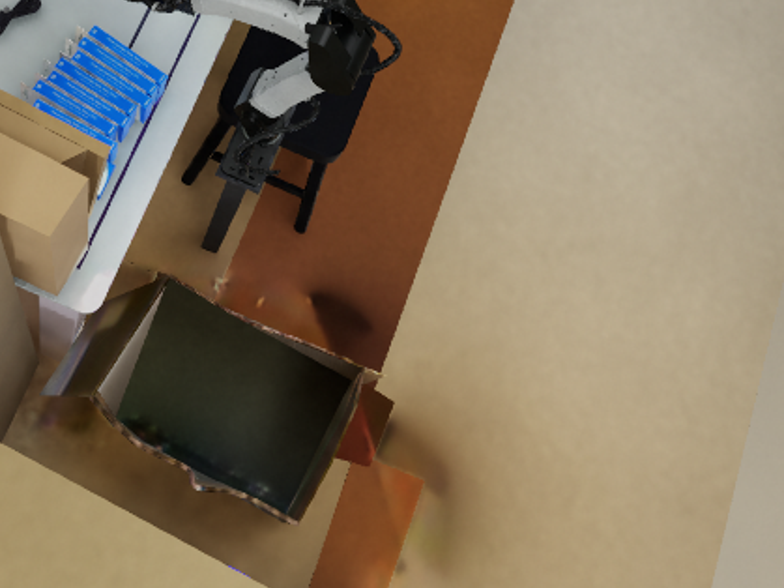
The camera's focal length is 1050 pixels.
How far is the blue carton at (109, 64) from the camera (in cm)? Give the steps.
True span ~ 17.5 cm
Edges: (65, 40), (157, 91)
Span in pixels = sqrt((157 - 65)**2 + (91 - 40)**2) = 105 px
Depth = focal length * true span / span in pixels = 1050 * 17.5 / 105 = 175.0 cm
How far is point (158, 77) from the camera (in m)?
1.738
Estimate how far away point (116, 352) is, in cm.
201.2
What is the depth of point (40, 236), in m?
1.354
